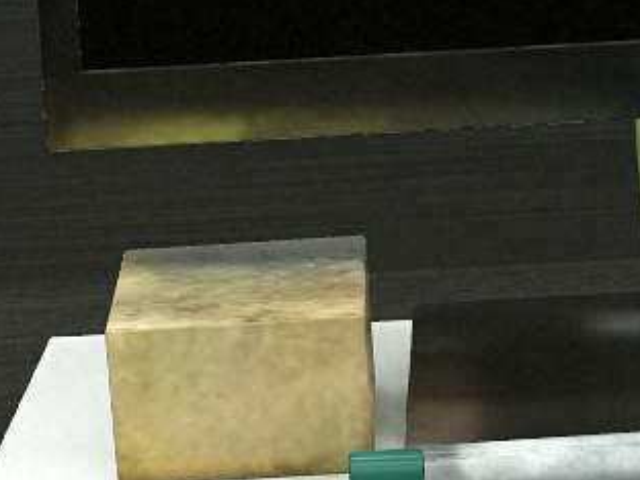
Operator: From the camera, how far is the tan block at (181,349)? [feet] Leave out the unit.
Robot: 4.6
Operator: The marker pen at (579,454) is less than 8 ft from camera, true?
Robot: Yes.
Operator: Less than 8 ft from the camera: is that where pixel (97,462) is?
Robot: Yes.
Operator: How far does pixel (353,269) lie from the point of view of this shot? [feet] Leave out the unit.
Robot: 4.8
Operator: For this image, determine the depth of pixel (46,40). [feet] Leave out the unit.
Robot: 4.5
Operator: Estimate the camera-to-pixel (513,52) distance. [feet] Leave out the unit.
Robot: 4.5
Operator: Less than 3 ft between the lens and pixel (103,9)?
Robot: No.
